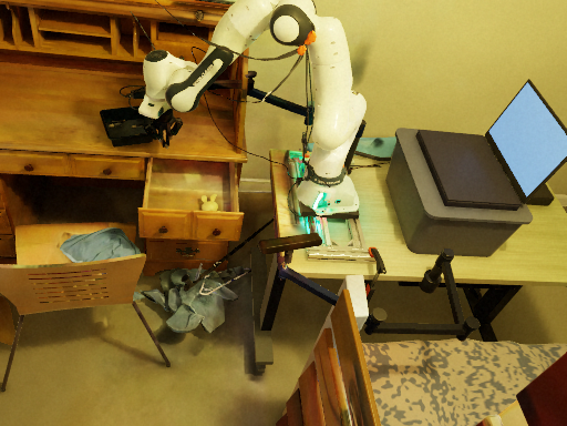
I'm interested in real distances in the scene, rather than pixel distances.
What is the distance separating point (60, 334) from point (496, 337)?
2053mm

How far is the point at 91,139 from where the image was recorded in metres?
1.833

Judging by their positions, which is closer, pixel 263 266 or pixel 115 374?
pixel 115 374

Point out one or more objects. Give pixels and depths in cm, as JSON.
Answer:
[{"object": "crumpled cloth", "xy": [192, 312], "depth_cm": 214.0}, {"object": "wooden chair", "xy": [39, 285], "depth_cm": 150.8}, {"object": "laptop", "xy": [524, 140], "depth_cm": 167.9}]

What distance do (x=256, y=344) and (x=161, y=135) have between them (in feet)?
3.092

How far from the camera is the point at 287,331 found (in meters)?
2.343

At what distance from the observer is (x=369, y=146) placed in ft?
8.981

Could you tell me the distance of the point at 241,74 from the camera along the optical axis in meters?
1.814

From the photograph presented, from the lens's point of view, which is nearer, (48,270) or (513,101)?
(48,270)

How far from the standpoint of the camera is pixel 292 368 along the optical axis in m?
2.220

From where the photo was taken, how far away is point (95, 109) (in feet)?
6.400

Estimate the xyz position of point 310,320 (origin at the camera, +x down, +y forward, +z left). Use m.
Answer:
(0.509, 2.407, -0.129)

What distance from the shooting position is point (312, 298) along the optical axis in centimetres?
249.2

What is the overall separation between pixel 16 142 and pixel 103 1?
57.4 cm

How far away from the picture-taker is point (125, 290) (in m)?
1.685

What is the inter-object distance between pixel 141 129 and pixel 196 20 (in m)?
0.448

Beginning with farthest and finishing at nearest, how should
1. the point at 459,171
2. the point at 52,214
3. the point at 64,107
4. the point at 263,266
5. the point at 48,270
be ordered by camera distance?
the point at 52,214
the point at 263,266
the point at 64,107
the point at 459,171
the point at 48,270

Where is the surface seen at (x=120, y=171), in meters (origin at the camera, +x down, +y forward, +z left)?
(-0.156, 1.894, 0.612)
